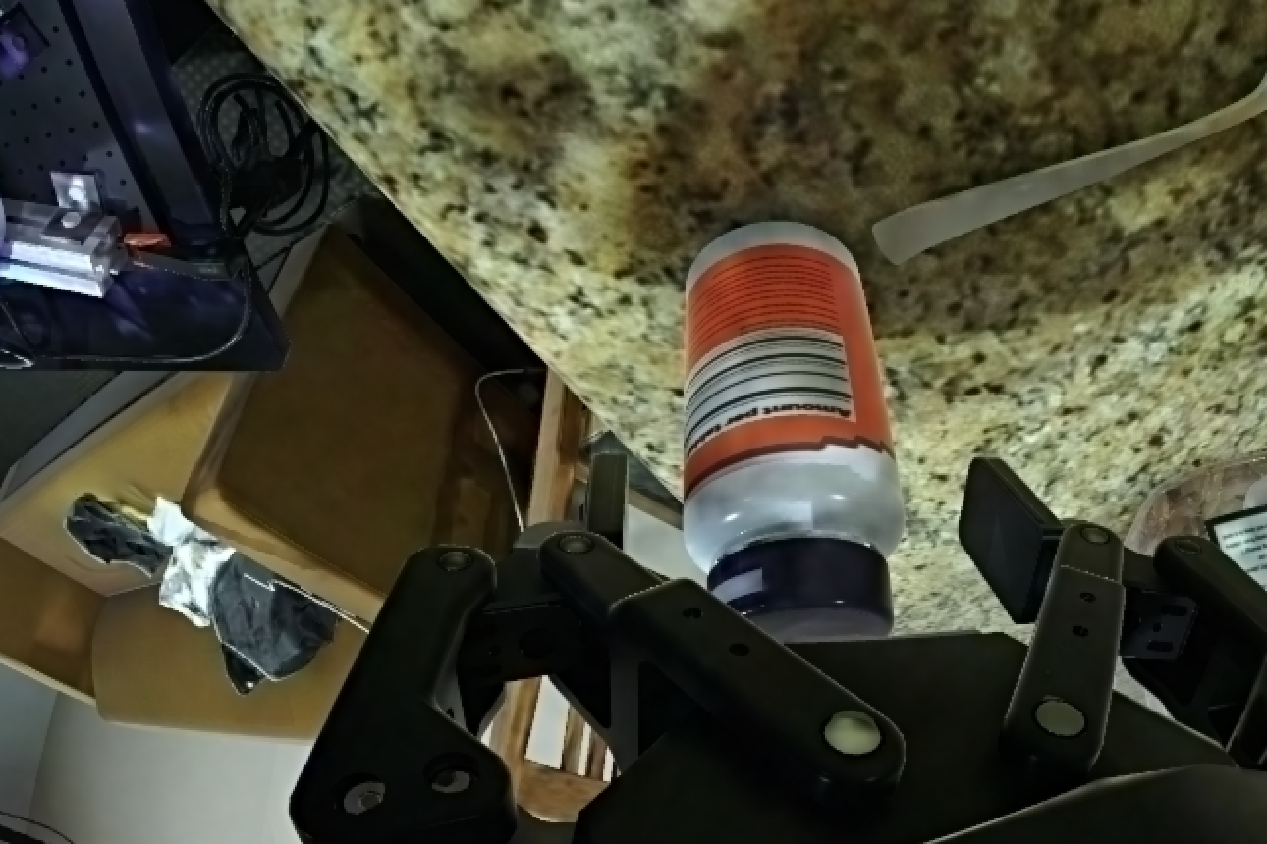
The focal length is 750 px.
Q: Planning a pinch grasp on the pill bottle at (x=788, y=436): how wide is it?
A: around 4.7 cm
Q: If I'm looking through this camera, how far away is the pill bottle at (x=788, y=436)?
A: around 15.2 cm
